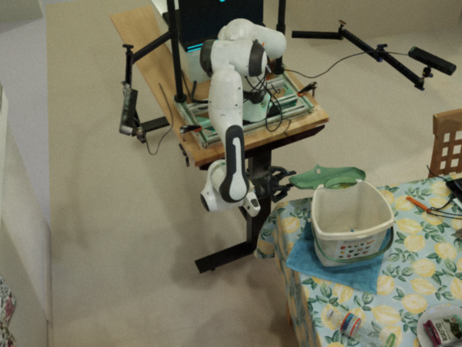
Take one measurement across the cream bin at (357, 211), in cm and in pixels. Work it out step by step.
Physical span ≈ 27.1 cm
Edges: (310, 224), (384, 196)
Apparent span = √((384 - 310)² + (224 - 196)²) = 79 px
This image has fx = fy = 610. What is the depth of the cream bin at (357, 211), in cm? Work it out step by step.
Depth = focal length × physical span / apparent span = 610 × 27.1 / 79 = 209.3 cm
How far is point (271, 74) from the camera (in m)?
2.746
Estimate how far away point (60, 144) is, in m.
3.627
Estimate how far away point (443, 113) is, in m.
2.365
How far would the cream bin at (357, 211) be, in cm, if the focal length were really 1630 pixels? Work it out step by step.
Depth = focal length × physical span / apparent span = 1630 × 27.1 / 79 = 559.2 cm
